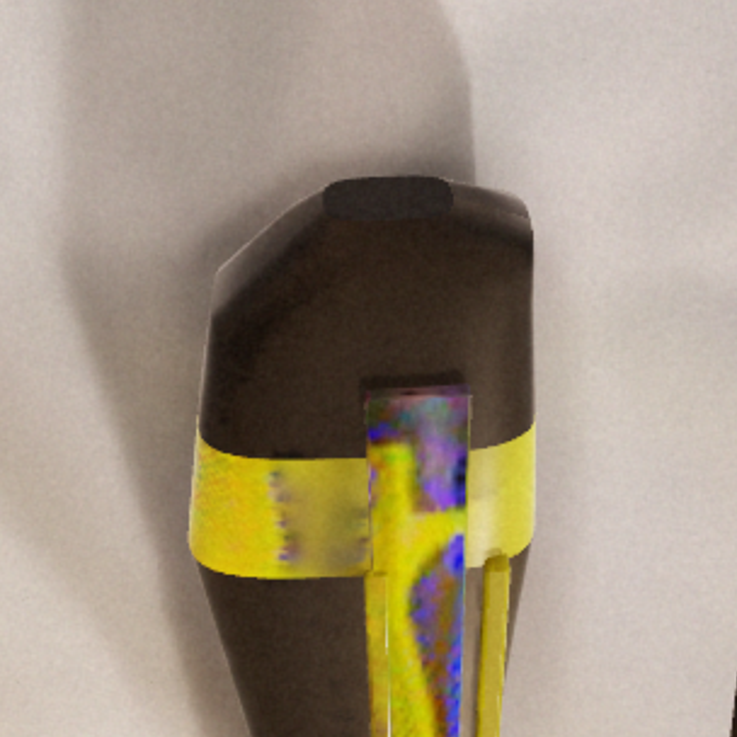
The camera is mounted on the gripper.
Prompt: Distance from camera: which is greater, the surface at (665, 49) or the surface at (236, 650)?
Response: the surface at (236, 650)

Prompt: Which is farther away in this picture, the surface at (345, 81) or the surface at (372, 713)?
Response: the surface at (372, 713)

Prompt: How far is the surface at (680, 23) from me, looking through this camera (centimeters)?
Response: 12.1 cm

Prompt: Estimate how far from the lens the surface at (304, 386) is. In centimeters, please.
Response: 12.1 cm

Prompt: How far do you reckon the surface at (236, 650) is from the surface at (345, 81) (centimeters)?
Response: 6.4 cm

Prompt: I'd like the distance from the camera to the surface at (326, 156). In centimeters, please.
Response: 12.8 cm

